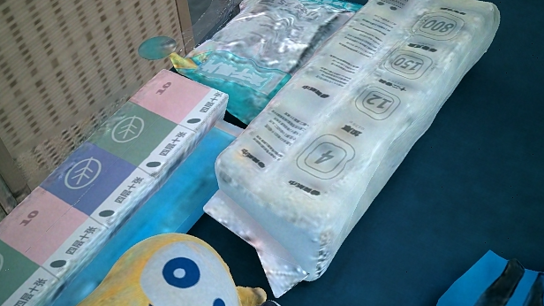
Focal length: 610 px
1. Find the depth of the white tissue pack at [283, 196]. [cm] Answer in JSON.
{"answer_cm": 45.2}
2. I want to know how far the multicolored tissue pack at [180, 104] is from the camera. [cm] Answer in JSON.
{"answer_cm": 56.0}
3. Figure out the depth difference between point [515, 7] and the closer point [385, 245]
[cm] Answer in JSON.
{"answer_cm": 19.3}
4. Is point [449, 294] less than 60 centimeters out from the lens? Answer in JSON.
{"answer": true}
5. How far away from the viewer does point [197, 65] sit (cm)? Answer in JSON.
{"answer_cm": 62.6}
